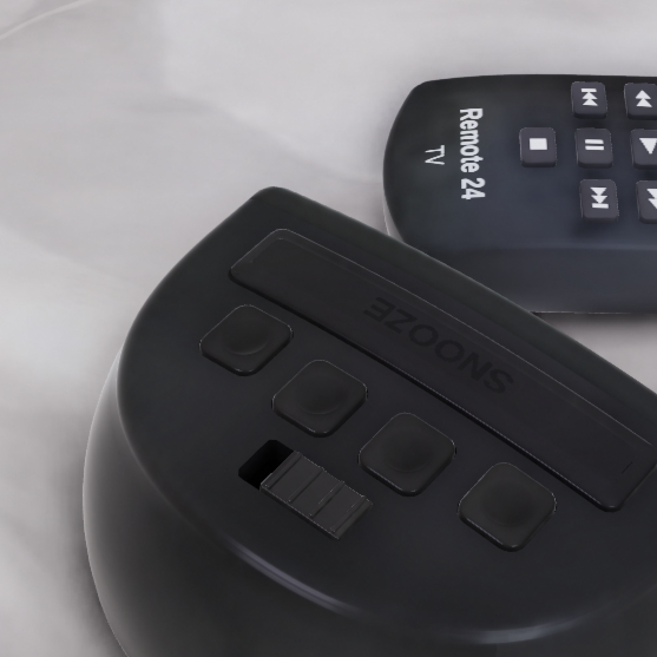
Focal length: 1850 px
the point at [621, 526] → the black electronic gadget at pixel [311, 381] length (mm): 47
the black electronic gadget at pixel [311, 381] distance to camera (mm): 257
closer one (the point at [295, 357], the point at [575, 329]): point at [295, 357]
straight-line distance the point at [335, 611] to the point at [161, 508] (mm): 30
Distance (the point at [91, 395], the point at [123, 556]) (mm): 52
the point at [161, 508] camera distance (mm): 251
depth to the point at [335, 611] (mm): 236
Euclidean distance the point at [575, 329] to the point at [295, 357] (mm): 82
